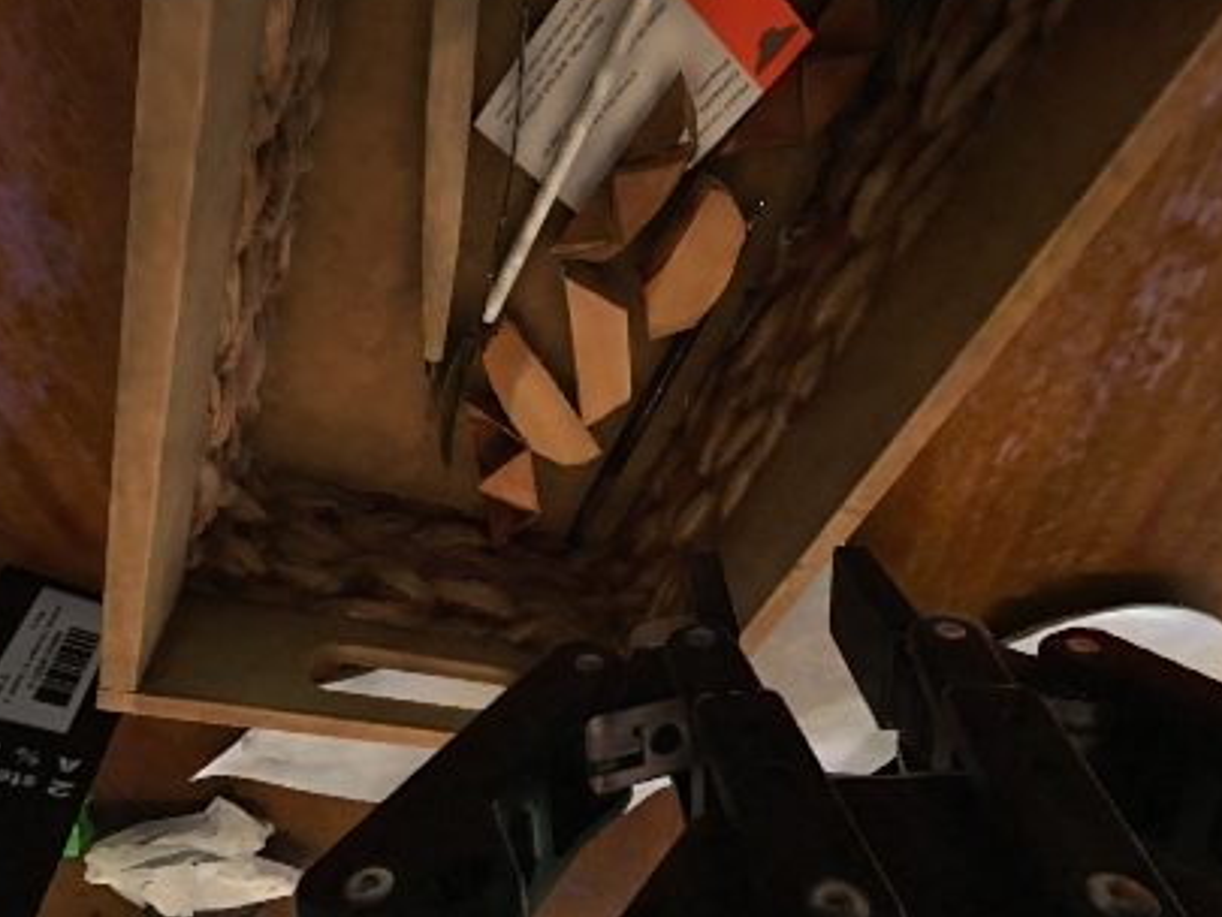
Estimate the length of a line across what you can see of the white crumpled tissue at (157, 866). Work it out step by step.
Actual span ≈ 12.0 cm
Edge pixels: (90, 882), (265, 843)
Span in pixels = √((265 - 90)² + (882 - 843)²) = 179 px
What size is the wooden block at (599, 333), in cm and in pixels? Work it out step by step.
Actual span ≈ 5.3 cm
Edge pixels: (591, 268), (609, 412)
Span in pixels = √((609 - 591)² + (412 - 268)²) = 145 px
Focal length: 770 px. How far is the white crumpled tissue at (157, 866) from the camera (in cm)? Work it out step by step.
Distance from the camera = focal length · actual span / span in pixels = 770 · 12.0 / 179 = 51.6 cm
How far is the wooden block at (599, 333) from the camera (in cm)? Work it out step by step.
Distance from the camera = focal length · actual span / span in pixels = 770 · 5.3 / 145 = 28.1 cm
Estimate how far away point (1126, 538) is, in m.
0.43
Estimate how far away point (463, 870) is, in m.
0.08
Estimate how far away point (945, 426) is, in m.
0.36
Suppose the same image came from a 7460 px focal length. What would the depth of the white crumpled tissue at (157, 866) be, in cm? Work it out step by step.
Distance from the camera = focal length · actual span / span in pixels = 7460 · 12.0 / 179 = 500.1 cm
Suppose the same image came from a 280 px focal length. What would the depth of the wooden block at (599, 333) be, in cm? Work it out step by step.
Distance from the camera = focal length · actual span / span in pixels = 280 · 5.3 / 145 = 10.2 cm
